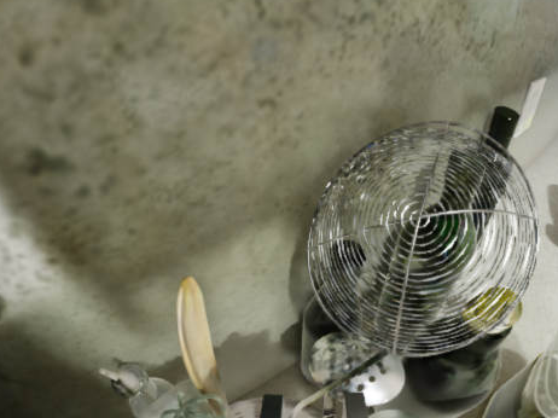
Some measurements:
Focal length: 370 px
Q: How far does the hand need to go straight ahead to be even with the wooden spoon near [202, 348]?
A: 8.0 cm
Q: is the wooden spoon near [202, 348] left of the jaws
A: yes
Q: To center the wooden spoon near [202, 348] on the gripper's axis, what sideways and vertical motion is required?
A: 6.8 cm left / 3.1 cm down
